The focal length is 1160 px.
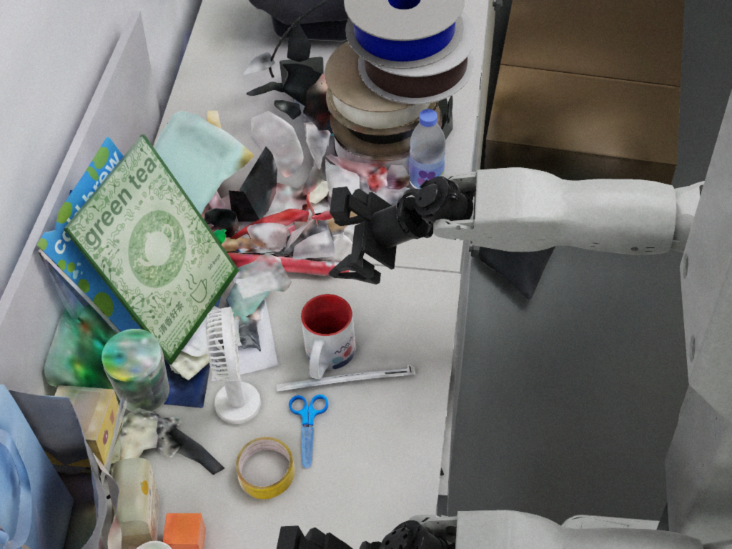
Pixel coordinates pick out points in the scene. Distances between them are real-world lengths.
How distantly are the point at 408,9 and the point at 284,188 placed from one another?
393 mm

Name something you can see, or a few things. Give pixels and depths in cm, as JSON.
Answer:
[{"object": "white mug", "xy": [319, 326], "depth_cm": 187.7}, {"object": "green box", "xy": [169, 303], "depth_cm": 181.7}, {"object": "blue scissors", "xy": [305, 412], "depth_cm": 179.3}, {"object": "translucent jar", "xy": [124, 364], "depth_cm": 172.5}, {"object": "dark grey strip", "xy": [192, 451], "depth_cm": 176.3}, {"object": "clear bottle", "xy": [427, 169], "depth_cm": 202.6}]

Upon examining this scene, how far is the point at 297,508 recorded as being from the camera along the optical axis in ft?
5.583

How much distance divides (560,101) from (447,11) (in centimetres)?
134.8

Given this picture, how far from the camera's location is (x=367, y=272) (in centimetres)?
171.9

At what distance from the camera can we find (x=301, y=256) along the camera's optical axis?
1.956m

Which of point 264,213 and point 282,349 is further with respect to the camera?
point 264,213

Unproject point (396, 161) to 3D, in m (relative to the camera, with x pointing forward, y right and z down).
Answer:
(2.053, 0.054, -0.199)

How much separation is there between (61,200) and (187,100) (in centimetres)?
54.8

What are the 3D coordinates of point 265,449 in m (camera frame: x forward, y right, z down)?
(1.760, -0.152, 0.265)

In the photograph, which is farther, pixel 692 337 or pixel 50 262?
pixel 50 262

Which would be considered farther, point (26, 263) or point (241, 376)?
point (241, 376)

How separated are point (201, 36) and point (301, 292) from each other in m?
0.694

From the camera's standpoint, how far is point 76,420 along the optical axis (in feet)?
5.220

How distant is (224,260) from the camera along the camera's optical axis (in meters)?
1.904

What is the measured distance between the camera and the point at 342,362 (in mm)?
1842

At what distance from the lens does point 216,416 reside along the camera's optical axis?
1.802 meters

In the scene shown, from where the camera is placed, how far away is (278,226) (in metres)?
1.947
